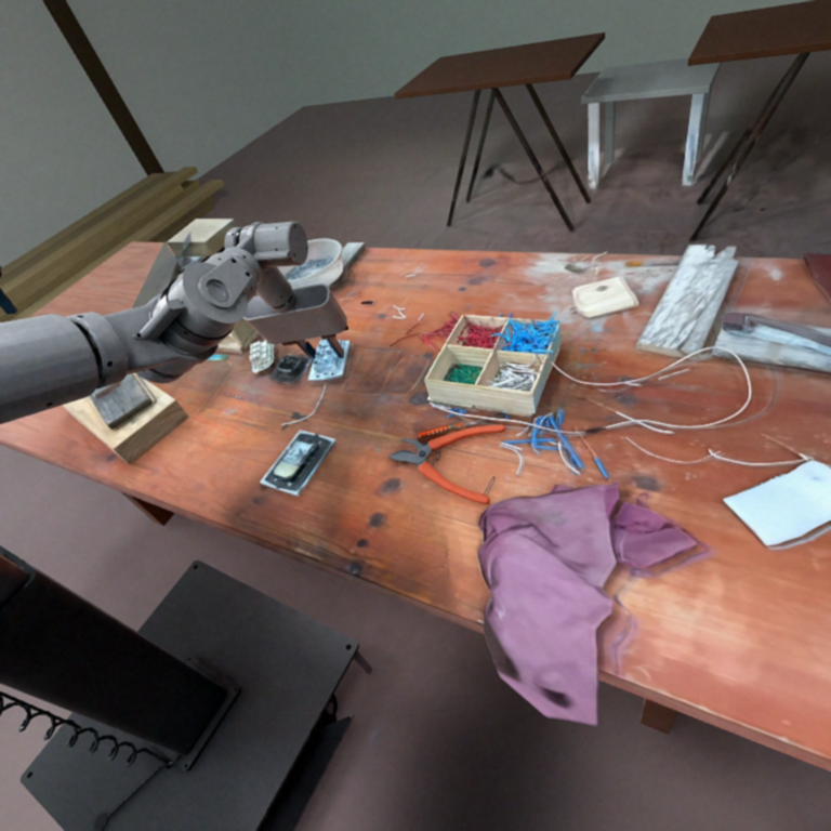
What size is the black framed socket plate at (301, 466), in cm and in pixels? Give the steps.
Actual span: about 12.3 cm
Edges: (278, 489), (318, 433)
Span in the image = sqrt((318 - 278)^2 + (489 - 433)^2) = 69 px
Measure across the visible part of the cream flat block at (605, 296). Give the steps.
Actual span: about 10.0 cm
Edges: (574, 304), (627, 291)
Span in the image = sqrt((627 - 574)^2 + (304 - 291)^2) = 55 px
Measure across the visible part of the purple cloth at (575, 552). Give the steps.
Actual span: about 28.5 cm
Edges: (505, 681), (615, 481)
Span in the image = sqrt((615 - 505)^2 + (681 - 481)^2) = 228 px
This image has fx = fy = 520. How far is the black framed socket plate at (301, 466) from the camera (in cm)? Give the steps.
Distance = focal length * actual span / span in the image = 520 * 12.3 / 69 = 92.7 cm
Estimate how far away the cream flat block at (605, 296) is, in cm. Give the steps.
Distance = focal length * actual span / span in the image = 520 * 10.0 / 55 = 94.5 cm
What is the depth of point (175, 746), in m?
1.047
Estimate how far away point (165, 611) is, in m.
1.350
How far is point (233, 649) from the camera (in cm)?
123.3
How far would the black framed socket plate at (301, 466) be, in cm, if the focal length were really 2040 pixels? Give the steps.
Distance = focal length * actual span / span in the image = 2040 * 12.3 / 69 = 363.7 cm
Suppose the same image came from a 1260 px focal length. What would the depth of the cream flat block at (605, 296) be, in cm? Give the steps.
Distance = focal length * actual span / span in the image = 1260 * 10.0 / 55 = 229.1 cm
